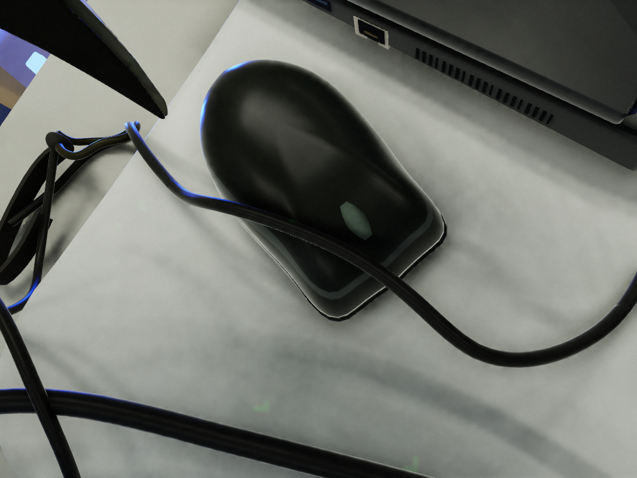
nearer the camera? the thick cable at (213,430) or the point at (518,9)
thick cable at (213,430)
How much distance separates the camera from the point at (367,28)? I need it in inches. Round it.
7
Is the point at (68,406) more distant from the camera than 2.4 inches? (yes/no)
yes
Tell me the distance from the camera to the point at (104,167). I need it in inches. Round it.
10
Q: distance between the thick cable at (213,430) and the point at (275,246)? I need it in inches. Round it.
2
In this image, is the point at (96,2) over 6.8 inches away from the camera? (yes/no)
yes
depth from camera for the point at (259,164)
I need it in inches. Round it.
6
